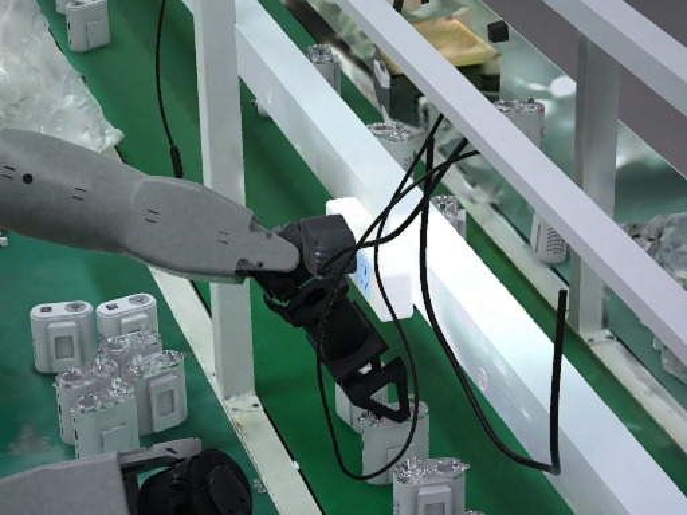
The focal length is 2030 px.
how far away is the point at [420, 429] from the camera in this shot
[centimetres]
217cm

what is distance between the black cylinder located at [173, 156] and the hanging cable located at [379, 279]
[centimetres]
88cm

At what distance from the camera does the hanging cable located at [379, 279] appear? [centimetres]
164cm

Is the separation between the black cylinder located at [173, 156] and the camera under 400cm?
yep

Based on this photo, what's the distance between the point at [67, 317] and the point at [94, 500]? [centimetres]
95cm

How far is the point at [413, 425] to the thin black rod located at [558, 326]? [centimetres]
34cm

